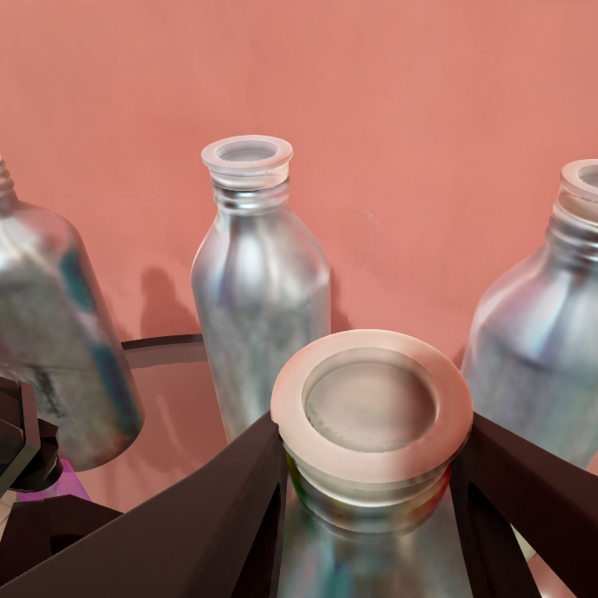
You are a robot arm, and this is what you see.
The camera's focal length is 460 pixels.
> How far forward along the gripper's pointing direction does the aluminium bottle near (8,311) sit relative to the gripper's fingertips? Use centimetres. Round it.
roughly 13 cm
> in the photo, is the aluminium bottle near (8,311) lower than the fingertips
no
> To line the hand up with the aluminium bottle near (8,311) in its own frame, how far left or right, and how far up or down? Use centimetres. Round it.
left: 17 cm; down: 3 cm
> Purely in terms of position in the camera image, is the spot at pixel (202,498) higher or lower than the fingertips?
lower
